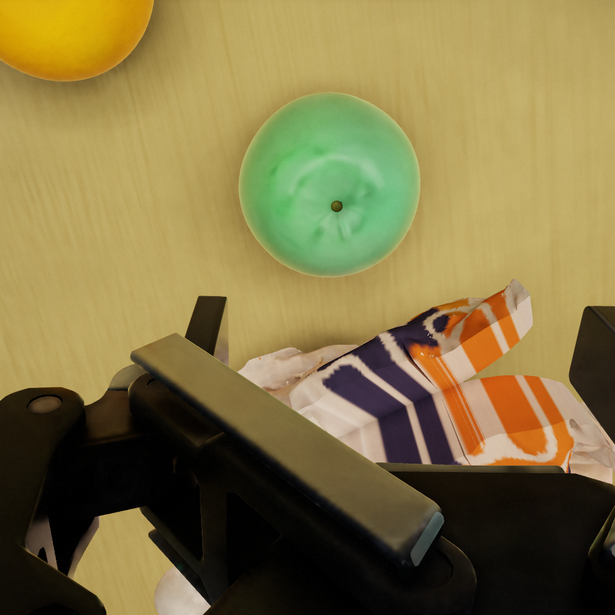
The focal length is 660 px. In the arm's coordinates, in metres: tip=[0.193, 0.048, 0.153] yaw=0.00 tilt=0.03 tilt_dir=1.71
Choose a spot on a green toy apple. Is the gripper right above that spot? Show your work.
Green toy apple: at (333, 175)
Spot straight below the gripper: (360, 213)
Gap right in the picture ≈ -0.012 m
Gap up in the picture ≈ 0.015 m
Picture right, in the arm's axes = (cos(yaw), sin(yaw)) = (cos(0.00), sin(0.00)) = (1.000, 0.000)
Picture up, in the arm's axes = (-sin(yaw), cos(yaw)) = (0.000, 1.000)
Move = gap right * picture right + gap up * picture up = -0.012 * (1.000, 0.000) + 0.015 * (0.000, 1.000) = (-0.012, 0.015) m
New position = tip + move = (0.193, 0.048) + (-0.012, 0.015) = (0.181, 0.063) m
Length of the move = sqrt((-0.012)^2 + 0.015^2) = 0.019 m
Lined up (within 0.02 m)? 0.019 < 0.02, so yes
